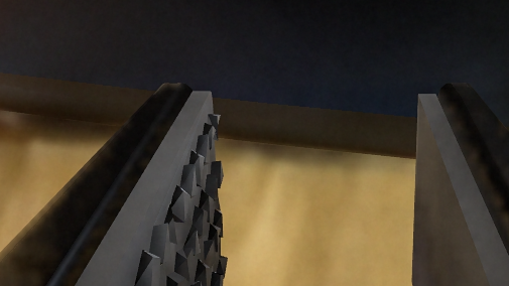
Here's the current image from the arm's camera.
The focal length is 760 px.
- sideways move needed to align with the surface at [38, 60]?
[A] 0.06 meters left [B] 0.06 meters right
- [A]
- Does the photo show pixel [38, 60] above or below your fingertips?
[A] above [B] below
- [A]
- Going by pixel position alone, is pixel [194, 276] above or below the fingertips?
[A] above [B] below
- [B]
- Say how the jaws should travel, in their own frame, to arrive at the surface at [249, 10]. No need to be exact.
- 0.02 meters left, 0.01 meters up, 0.08 meters forward
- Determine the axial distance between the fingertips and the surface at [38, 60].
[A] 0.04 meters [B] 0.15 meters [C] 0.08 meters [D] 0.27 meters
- [C]
